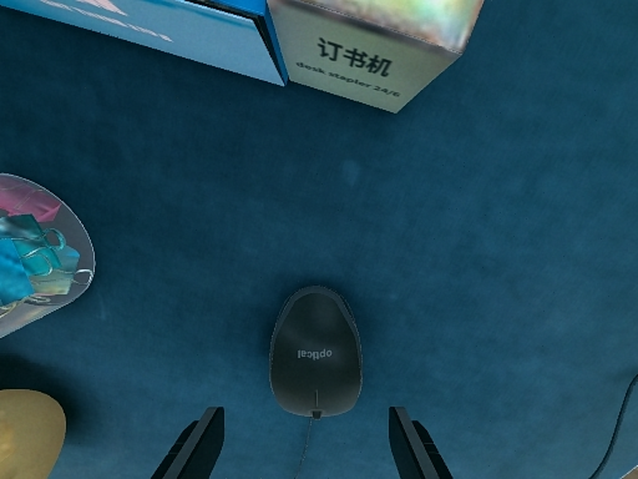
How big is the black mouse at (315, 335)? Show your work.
Real span ≈ 9.5 cm
Edge pixels: (315, 284), (315, 418)
Apparent span = 418 − 284 = 134 px
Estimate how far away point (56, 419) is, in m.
0.157
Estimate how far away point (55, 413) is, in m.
0.159
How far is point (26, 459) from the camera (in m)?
0.134
